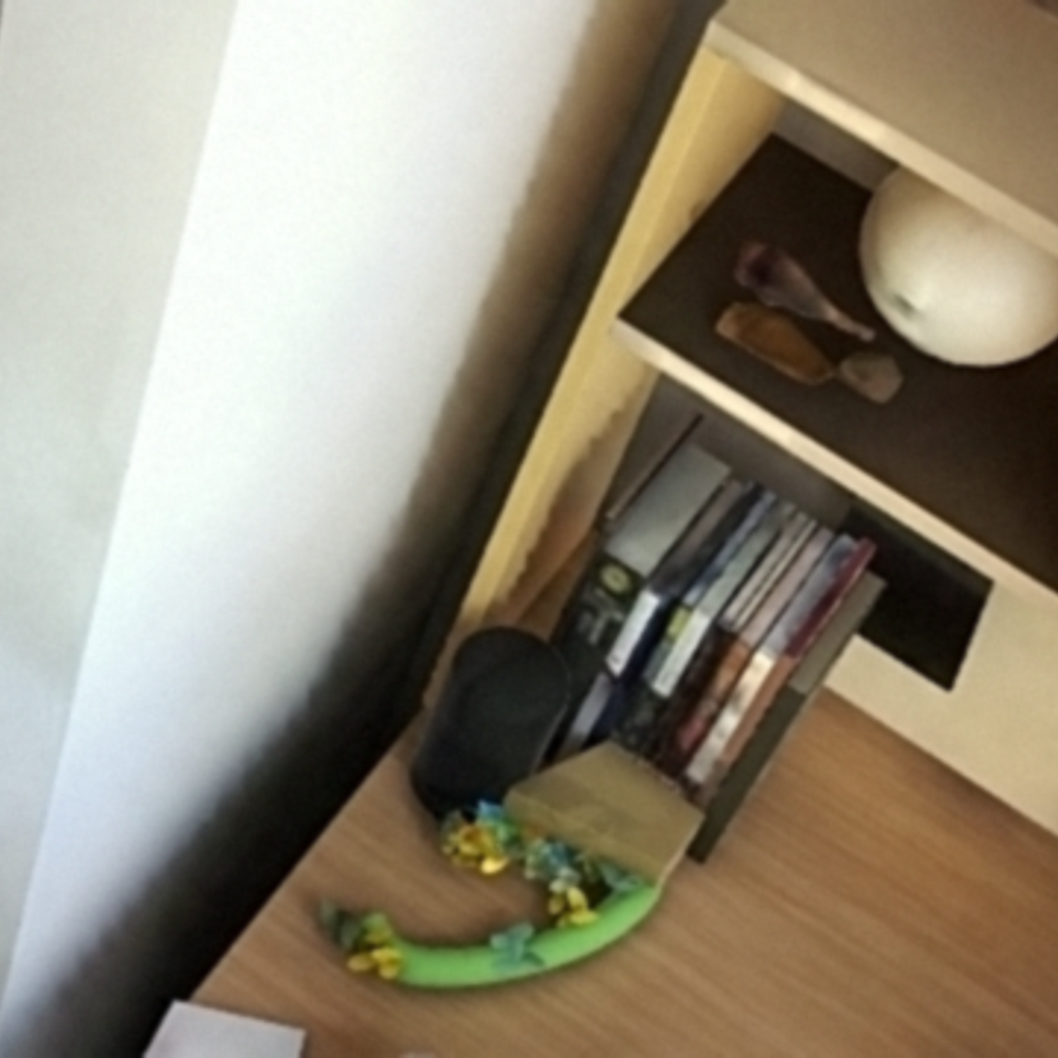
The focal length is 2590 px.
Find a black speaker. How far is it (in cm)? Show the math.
Location: (501, 724)
Edges: (435, 701), (543, 755)
Size in pixels = √((543 - 435)² + (755 - 701)²) = 121 px
Real size ≈ 9.6 cm
Depth = focal length · real size / size in pixels = 2590 · 9.6 / 121 = 205.5 cm
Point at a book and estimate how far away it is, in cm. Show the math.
Location: (742, 697)
Edges: (679, 795), (847, 535)
Size in pixels = √((847 - 679)² + (795 - 535)²) = 310 px
Real size ≈ 25.0 cm
Depth = focal length · real size / size in pixels = 2590 · 25.0 / 310 = 208.9 cm
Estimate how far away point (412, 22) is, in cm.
141.7
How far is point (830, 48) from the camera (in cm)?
160.6
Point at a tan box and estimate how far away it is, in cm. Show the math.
Location: (568, 809)
Edges: (541, 771), (686, 849)
Size in pixels = √((686 - 541)² + (849 - 771)²) = 165 px
Real size ≈ 13.0 cm
Depth = focal length · real size / size in pixels = 2590 · 13.0 / 165 = 204.1 cm
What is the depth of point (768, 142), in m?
1.946
